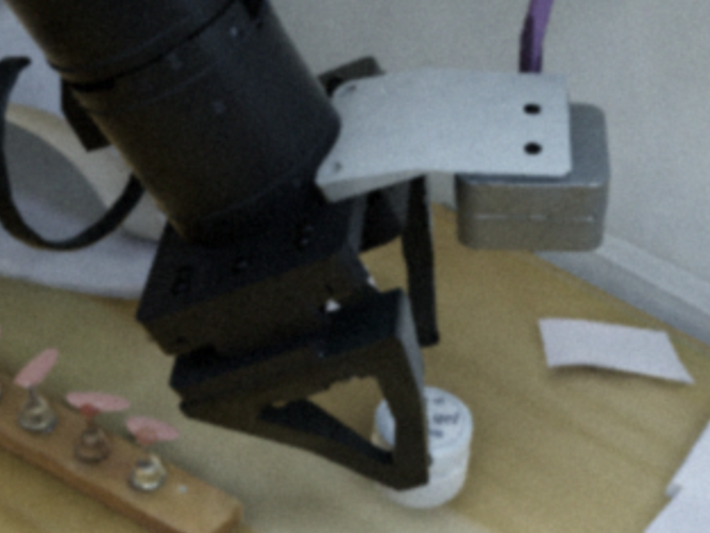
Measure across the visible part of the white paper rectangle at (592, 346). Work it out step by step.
True size ≈ 5.5 cm
Endpoints: (544, 341), (677, 356)
Size in pixels = √((677 - 544)² + (356 - 341)²) = 134 px
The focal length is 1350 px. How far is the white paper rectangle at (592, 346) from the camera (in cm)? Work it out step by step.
Distance from the camera = focal length · true size / size in pixels = 1350 · 5.5 / 134 = 55.4 cm
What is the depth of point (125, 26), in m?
0.327
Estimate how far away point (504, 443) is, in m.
0.499
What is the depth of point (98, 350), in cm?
50.2
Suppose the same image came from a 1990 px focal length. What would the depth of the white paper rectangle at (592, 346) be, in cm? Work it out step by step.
Distance from the camera = focal length · true size / size in pixels = 1990 · 5.5 / 134 = 81.7 cm
